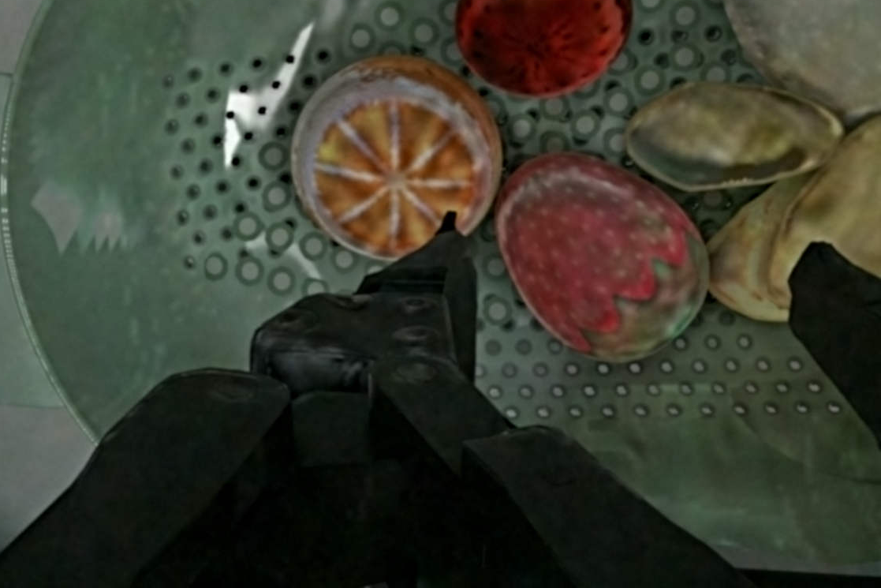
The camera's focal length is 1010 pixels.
You point straight at the red round fruit at (541, 14) after moving 0.5 inches to the left and 1.7 inches up.
The axial distance from the jaws to the red round fruit at (541, 14) is 2.4 inches.
Aligning the TCP with pixel (2, 165) requires a shift to the left.
Seen from the camera, the pink red strawberry at (581, 260) lies at a depth of 10.1 inches.
